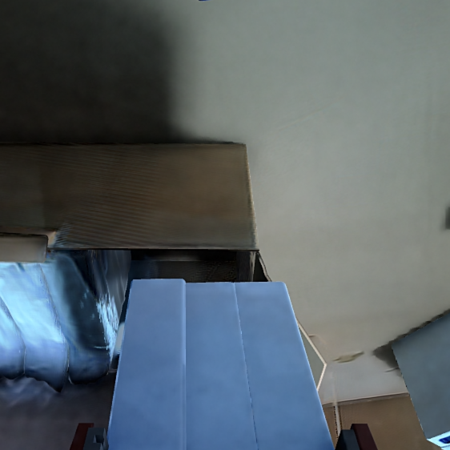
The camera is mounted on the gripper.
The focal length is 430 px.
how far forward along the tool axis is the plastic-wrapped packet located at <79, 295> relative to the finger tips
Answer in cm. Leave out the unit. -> 9.4
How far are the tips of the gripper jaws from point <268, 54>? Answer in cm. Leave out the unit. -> 18.7
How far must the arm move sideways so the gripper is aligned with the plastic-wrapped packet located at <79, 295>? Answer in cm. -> left 6.5
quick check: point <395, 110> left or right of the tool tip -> right
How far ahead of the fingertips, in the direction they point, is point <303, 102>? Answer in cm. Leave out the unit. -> 17.6
